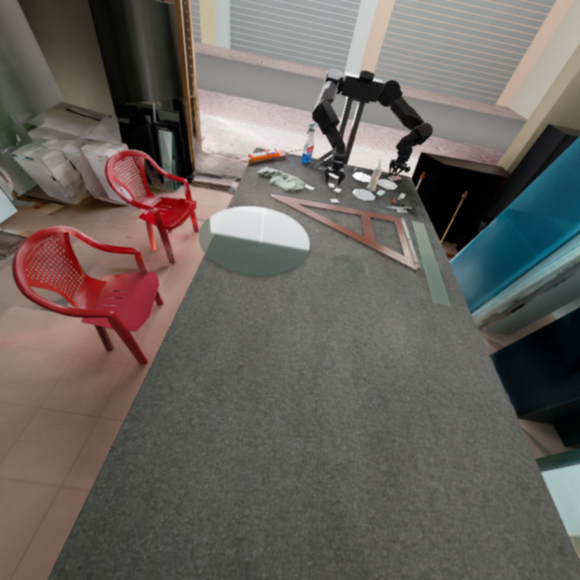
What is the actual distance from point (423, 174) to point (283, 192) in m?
1.740

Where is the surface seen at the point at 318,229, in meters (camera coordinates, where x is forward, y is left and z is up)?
(1.545, -0.154, 0.331)

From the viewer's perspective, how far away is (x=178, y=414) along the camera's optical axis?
0.810 metres

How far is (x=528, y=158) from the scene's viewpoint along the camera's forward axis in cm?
238.5

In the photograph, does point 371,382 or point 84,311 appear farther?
point 84,311

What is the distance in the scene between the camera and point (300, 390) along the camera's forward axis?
91.2 centimetres

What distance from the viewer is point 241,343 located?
0.996m

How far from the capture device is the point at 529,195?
208.6cm

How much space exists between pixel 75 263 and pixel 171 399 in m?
1.132

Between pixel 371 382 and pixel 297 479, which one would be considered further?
pixel 371 382

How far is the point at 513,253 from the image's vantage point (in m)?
2.079

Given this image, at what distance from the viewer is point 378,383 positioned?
971mm

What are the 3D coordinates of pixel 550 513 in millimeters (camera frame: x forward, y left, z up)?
(781, -718, -614)

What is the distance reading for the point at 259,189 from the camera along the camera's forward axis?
68.63 inches

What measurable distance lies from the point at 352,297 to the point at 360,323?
0.136m

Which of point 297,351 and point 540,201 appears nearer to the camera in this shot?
point 297,351

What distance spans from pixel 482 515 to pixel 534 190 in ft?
7.356
